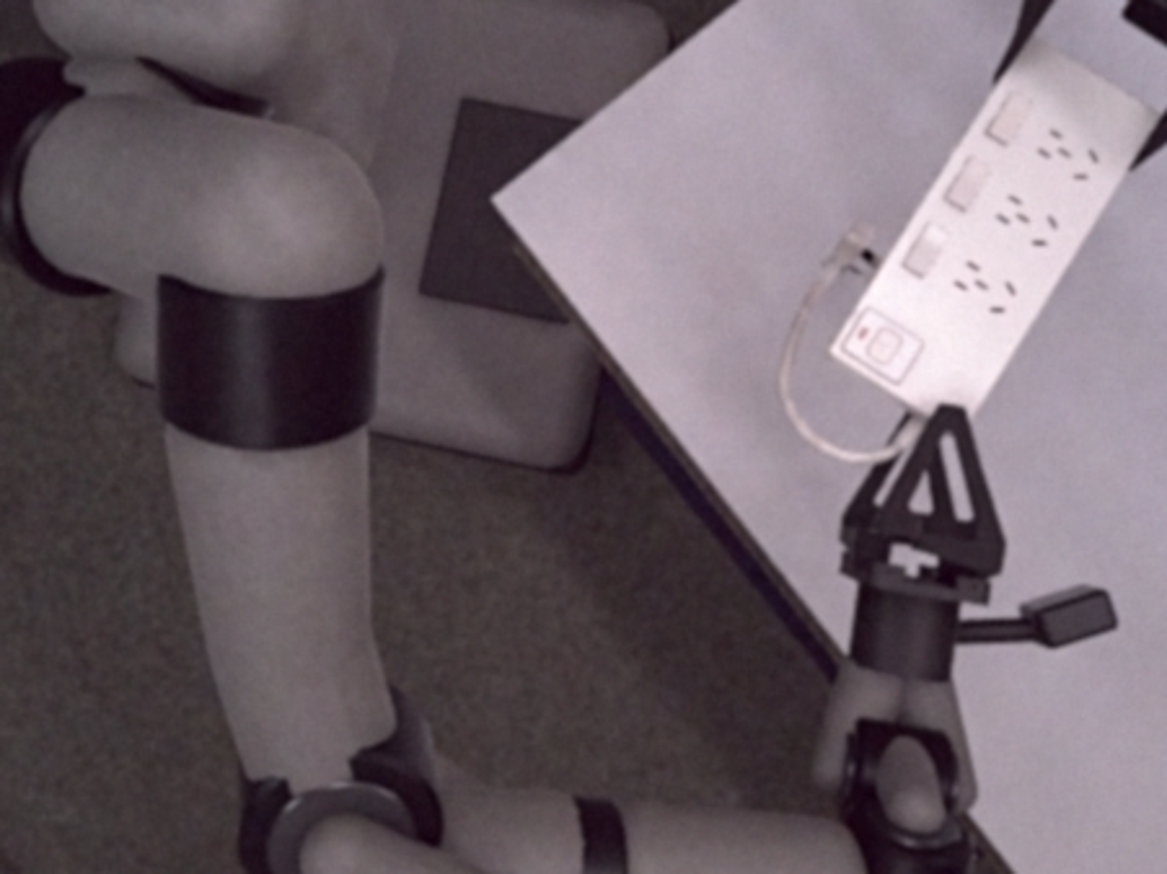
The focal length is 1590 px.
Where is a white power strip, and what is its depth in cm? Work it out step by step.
Pixel: (1064, 159)
Edge pixels: (890, 398), (1093, 72)
Span in the image = √((1093 - 890)² + (398 - 72)²) = 384 px
Physical span ≈ 21.7 cm
Depth = focal length · physical span / span in the image = 1590 · 21.7 / 384 = 89.9 cm
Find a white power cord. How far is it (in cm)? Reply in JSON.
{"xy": [839, 252], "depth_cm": 103.5}
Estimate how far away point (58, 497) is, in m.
1.718
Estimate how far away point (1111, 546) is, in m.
1.099
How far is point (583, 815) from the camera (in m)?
0.732
